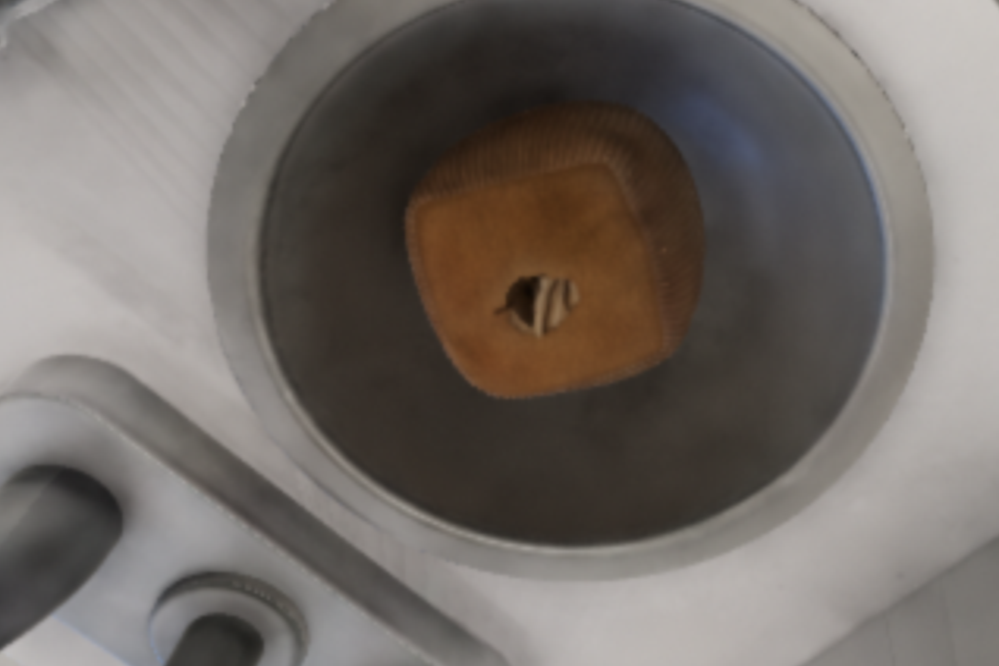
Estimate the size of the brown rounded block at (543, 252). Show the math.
Real size ≈ 7.4 cm
Edge pixels: (418, 288), (700, 208)
Apparent size = sqrt((700 - 418)^2 + (288 - 208)^2) = 293 px
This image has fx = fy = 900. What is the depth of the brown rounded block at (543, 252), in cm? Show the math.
Depth = focal length * real size / apparent size = 900 * 7.4 / 293 = 22.7 cm
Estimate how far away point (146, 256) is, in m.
0.204
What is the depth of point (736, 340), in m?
0.258
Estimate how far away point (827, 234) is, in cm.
23.0
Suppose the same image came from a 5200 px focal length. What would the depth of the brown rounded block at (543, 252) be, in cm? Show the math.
Depth = focal length * real size / apparent size = 5200 * 7.4 / 293 = 131.3 cm
